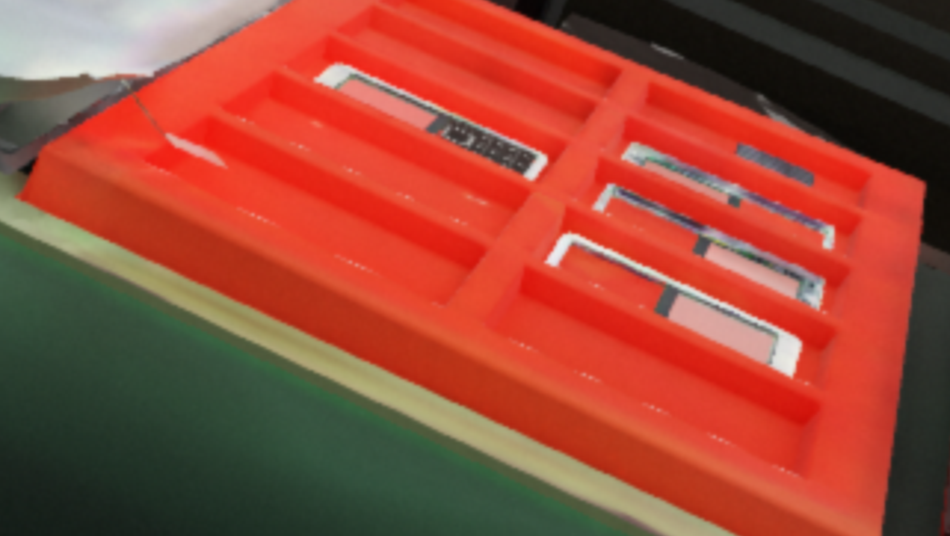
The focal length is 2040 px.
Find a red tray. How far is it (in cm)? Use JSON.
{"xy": [682, 427], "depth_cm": 84.4}
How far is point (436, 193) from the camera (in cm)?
100.2
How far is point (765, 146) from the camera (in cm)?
124.3
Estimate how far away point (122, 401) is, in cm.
76.0
